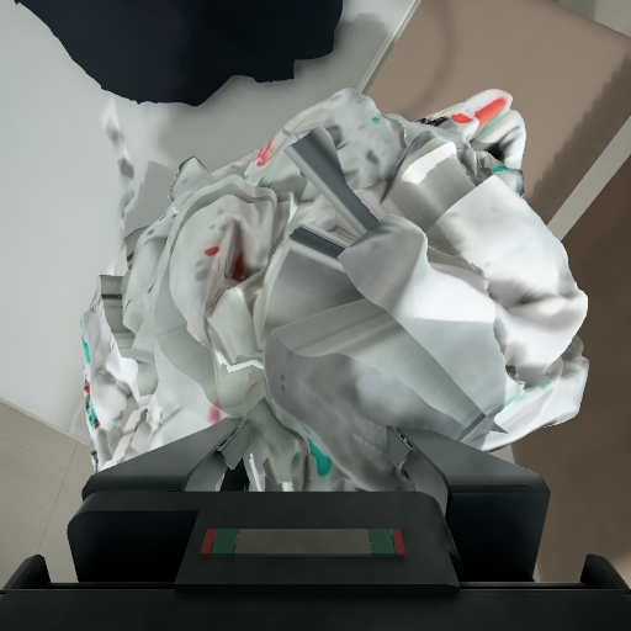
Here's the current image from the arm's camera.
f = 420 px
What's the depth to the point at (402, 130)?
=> ~17.3 centimetres
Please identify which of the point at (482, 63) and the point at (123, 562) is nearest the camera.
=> the point at (123, 562)
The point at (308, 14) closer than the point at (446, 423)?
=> no
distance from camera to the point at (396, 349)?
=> ~12.4 centimetres
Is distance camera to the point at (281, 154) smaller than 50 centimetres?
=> yes
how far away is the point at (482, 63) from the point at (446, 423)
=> ~59.2 centimetres
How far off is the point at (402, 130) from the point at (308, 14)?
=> ~17.6 centimetres
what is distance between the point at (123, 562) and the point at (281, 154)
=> ~17.2 centimetres
